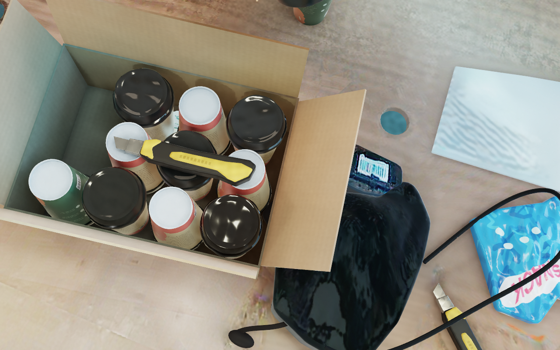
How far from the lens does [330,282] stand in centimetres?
82.0

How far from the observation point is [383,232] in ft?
2.759

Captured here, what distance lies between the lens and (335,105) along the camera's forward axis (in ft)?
2.622

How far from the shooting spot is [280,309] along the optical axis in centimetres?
82.4

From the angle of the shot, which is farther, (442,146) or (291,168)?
(442,146)

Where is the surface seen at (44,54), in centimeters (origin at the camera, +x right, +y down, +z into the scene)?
(-31.7, -16.2, 82.0)

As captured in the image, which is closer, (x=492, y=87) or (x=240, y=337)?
(x=240, y=337)

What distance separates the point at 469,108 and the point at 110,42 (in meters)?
0.579

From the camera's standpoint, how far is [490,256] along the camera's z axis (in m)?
0.929

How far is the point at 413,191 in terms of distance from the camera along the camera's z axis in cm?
92.0

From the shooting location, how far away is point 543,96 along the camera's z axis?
1.020 metres

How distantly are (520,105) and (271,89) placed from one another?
0.445 metres

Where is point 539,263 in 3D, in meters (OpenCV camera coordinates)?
(0.388, 0.133, 0.912)

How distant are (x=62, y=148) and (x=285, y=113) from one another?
0.348 metres

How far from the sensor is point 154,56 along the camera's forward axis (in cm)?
83.3

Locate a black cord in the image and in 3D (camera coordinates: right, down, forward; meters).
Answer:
[478,307], at (0.271, 0.181, 0.829)

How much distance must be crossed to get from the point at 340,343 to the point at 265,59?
1.266 feet

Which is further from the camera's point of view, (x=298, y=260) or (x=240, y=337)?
(x=240, y=337)
